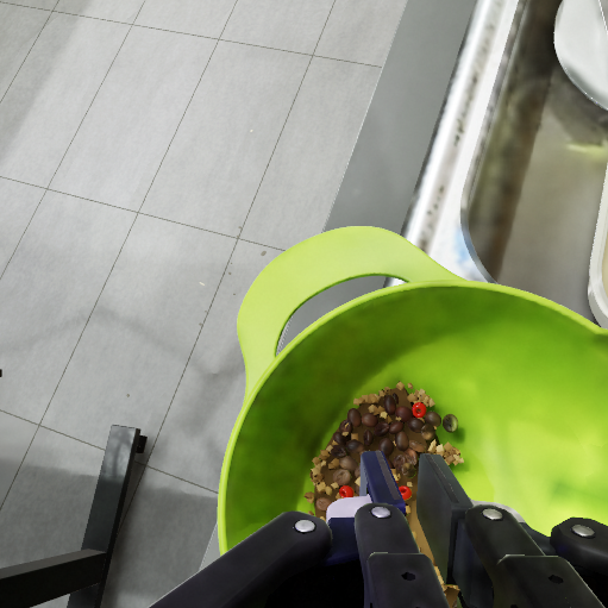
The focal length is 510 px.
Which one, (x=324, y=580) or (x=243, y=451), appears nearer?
(x=324, y=580)

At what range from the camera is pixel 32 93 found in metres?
1.61

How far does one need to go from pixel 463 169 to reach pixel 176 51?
4.914ft

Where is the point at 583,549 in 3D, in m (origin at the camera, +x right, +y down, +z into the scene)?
(0.058, 0.051, 0.102)

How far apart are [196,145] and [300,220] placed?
391mm

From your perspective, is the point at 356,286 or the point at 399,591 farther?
the point at 356,286

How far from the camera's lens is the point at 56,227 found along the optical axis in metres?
1.42

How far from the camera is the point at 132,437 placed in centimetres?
110.2

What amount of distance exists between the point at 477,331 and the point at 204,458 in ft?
3.31

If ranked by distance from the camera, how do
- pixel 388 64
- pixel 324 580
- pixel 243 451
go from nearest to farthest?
pixel 324 580
pixel 243 451
pixel 388 64

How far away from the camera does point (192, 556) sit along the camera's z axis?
107.1 cm

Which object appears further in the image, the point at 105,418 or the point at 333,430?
the point at 105,418

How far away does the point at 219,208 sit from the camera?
4.504 feet

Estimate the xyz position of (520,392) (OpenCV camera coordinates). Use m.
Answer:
(0.112, 0.046, 0.258)

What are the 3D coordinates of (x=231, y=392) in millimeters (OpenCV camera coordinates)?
(-172, 211, 1190)

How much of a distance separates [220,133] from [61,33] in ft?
2.29

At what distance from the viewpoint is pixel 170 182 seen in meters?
1.42

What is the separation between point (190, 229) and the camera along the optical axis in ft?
4.47

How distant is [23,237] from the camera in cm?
142.6

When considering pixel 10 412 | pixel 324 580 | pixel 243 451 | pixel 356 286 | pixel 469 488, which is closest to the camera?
pixel 324 580

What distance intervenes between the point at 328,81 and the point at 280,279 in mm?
1380

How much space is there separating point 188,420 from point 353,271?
1.04 meters

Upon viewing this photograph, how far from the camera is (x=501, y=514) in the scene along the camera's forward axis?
0.372 ft
